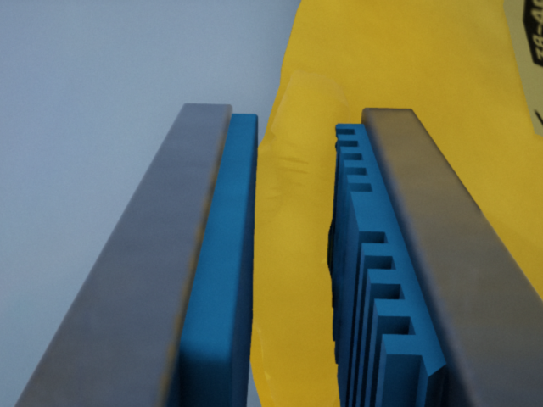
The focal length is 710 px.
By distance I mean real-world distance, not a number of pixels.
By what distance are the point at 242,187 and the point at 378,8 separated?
6.1 cm

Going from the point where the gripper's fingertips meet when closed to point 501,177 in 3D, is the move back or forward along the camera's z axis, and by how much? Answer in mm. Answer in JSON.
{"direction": "forward", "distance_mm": 18}

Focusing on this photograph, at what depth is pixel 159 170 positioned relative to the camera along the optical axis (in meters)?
0.06

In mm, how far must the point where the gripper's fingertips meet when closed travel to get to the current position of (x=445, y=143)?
28

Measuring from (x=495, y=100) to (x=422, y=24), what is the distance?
0.02m

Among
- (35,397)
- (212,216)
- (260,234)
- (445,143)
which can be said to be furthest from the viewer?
(445,143)

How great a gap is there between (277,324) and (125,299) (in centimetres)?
3.6

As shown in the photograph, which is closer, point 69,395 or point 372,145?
point 69,395

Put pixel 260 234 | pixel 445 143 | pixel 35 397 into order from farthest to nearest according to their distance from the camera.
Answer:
pixel 445 143, pixel 260 234, pixel 35 397

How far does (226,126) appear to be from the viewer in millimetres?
75

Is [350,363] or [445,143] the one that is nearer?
[350,363]

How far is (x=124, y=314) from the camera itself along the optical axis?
0.136 feet

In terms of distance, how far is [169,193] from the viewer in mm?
58

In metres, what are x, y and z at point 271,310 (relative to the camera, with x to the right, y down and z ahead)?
(0.000, 0.012, 0.077)

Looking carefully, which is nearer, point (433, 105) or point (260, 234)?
point (260, 234)

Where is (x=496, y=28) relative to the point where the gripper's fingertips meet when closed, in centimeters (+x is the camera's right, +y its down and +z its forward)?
(3.7, -3.0, 3.9)

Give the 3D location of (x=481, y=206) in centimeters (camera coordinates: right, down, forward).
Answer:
(2.9, 0.0, 9.8)

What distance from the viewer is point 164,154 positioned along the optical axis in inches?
2.61

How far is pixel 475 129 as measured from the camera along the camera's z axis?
10.7 cm

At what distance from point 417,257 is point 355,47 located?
2.28 inches

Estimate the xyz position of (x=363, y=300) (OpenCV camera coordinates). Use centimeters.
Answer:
(0.7, 0.7, 5.3)

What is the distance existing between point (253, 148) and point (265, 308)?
1.8cm

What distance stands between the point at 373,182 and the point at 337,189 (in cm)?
1.3

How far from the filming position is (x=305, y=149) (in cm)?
7.8

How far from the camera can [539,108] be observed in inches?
4.66

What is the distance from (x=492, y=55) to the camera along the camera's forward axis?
4.72 inches
